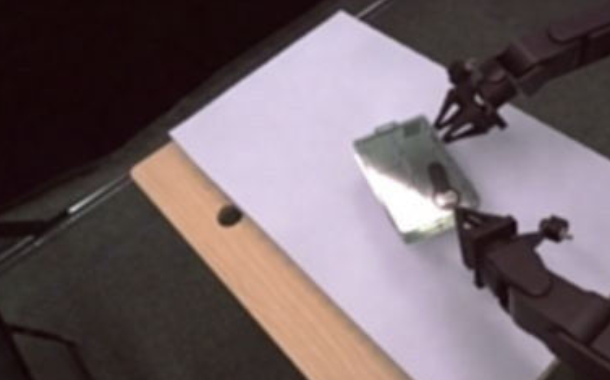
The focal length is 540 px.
> From the spot at (78, 246), how far is the clear plastic compartment box near (426, 170) (feet)?
4.4
> From where the camera stands, is the clear plastic compartment box near (426, 170) or the spot at (78, 246) closer?
clear plastic compartment box near (426, 170)
> I want to know how far the spot at (269, 8) is from the camera. (Unit: feet)
6.7
> How far off is the spot at (225, 358) from whoever took this picture (feet)?
4.8
> What's the length of the vector from the spot at (269, 8) to the spot at (225, 358) (feet)?
4.2
> Estimate the distance between the camera and the spot at (109, 181). (Unit: feet)
6.3
> How much larger is the depth of the spot at (227, 230) than that of the spot at (559, 306) (feet)?
1.2
